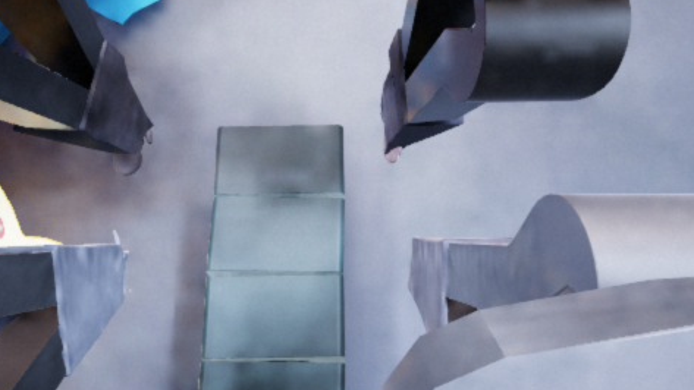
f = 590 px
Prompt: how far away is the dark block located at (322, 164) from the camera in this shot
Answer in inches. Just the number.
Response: 6.6

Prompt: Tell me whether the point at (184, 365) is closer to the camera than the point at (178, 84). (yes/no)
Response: yes

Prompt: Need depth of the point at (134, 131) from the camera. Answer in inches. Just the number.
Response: 5.9

